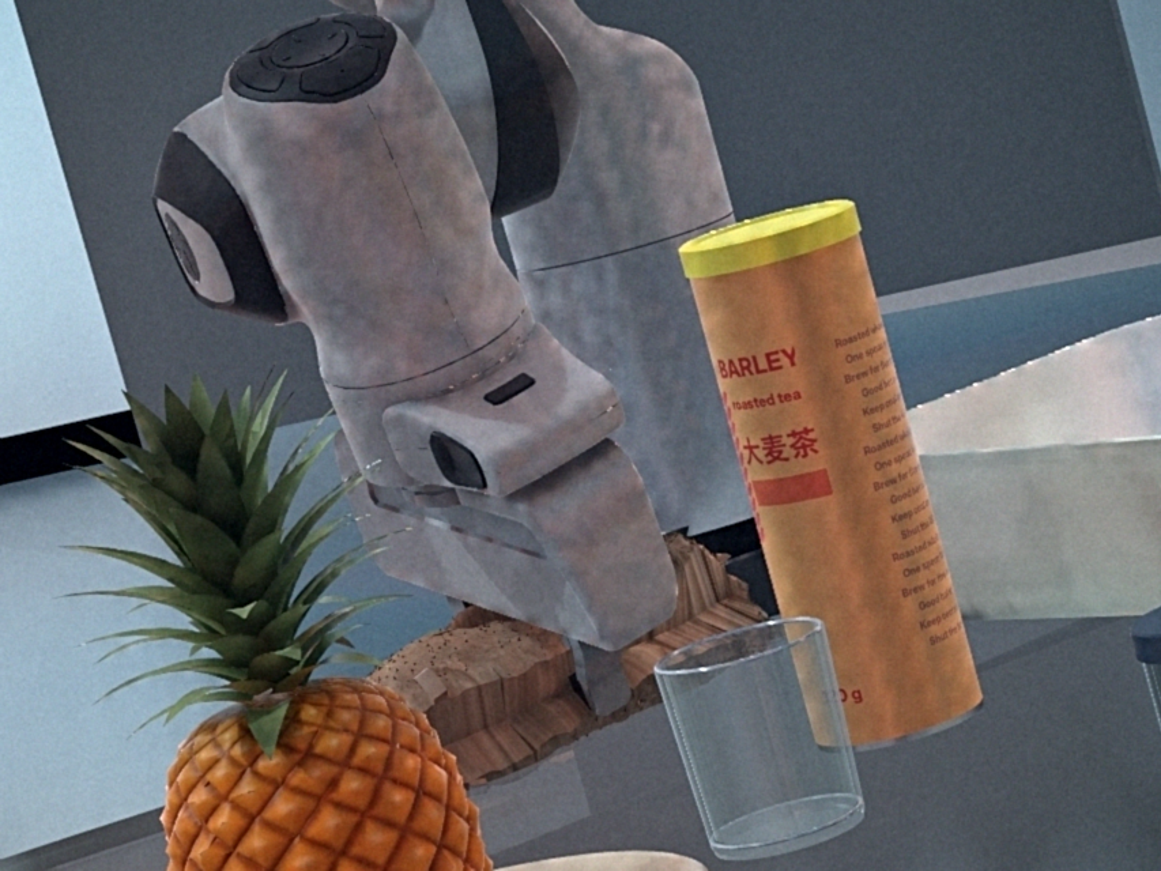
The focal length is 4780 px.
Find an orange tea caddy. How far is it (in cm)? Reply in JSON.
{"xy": [824, 340], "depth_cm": 176.3}
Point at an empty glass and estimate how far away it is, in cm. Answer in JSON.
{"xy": [735, 683], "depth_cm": 164.6}
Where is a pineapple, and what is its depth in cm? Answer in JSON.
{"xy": [377, 809], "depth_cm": 148.6}
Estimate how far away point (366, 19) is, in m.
1.891
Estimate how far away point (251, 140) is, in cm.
187.0
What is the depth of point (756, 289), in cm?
176.0
